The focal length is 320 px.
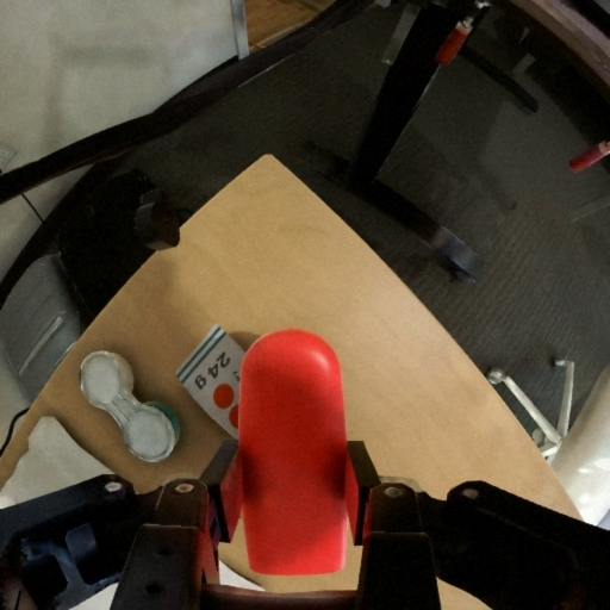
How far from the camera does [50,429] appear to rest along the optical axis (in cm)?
13.8

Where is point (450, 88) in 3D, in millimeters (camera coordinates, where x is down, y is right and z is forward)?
(-945, 638, 1047)

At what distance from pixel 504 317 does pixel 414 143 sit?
2.338 ft

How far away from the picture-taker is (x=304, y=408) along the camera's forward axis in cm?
9.6

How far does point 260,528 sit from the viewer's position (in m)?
0.097

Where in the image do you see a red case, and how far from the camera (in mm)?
(312,535), 98 mm

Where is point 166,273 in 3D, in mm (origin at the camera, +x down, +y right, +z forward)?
(-17, -74, 157)

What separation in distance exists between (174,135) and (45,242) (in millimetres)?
618

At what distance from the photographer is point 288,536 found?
9.7 centimetres

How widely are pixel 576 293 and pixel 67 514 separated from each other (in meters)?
1.572

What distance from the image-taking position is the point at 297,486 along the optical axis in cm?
9.7

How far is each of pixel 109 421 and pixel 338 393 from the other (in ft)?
0.454

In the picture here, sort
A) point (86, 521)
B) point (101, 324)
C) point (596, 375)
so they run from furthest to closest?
point (596, 375)
point (101, 324)
point (86, 521)

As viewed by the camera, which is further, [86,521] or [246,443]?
[246,443]

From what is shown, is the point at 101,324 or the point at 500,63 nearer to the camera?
the point at 101,324

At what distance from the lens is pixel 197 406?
6.02 inches

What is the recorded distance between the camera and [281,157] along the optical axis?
96.4 cm

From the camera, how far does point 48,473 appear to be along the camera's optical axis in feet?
0.452
